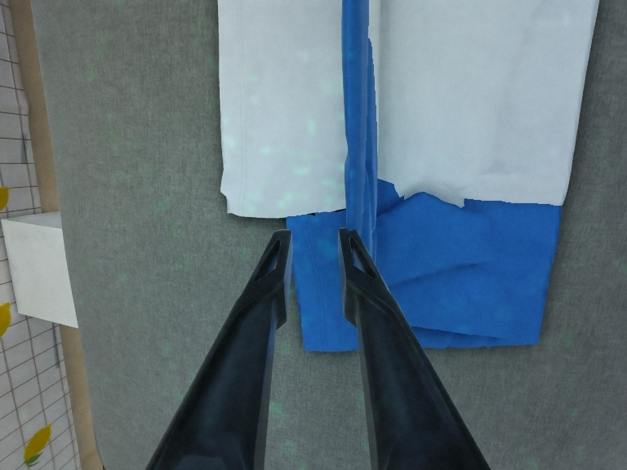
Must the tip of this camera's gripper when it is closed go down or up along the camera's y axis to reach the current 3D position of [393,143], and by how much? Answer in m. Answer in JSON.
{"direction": "up", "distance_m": 0.048}

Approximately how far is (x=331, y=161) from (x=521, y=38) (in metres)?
0.11

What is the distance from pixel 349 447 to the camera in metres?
0.25

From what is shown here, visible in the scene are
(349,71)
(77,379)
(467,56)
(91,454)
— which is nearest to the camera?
(349,71)

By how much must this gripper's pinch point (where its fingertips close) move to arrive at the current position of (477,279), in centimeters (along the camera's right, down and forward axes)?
(9.7, 2.8, 8.9)

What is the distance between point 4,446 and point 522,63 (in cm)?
108.8

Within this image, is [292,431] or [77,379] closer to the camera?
[292,431]

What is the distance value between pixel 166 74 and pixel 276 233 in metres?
0.18

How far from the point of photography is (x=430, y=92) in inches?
6.32

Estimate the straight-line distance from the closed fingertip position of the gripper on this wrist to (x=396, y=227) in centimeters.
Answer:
9.1

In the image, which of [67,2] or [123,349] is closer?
[67,2]

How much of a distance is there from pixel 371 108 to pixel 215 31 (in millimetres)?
139

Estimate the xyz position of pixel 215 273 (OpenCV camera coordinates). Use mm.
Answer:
(-76, 30, 239)

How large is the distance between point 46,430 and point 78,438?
0.421ft

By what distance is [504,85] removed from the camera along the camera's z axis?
16.1 centimetres

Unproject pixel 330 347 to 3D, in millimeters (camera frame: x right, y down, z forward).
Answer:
(12, 80, 220)

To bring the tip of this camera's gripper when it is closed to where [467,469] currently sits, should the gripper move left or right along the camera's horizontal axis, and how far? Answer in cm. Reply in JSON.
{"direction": "right", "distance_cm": 1.9}

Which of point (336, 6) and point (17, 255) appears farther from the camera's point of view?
point (17, 255)

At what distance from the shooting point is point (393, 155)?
6.58 inches

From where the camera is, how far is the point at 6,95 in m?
0.61

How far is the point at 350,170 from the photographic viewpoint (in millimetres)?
91

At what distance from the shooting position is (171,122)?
221mm

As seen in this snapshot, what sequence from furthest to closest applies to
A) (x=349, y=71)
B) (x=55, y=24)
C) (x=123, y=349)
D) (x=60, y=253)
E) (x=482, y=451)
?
(x=60, y=253) > (x=123, y=349) > (x=55, y=24) > (x=482, y=451) > (x=349, y=71)

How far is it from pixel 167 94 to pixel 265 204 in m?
0.11

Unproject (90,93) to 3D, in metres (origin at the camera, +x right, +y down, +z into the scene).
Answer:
(-0.177, -0.112, 0.245)

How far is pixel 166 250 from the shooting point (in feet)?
0.82

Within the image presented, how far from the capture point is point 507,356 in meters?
0.21
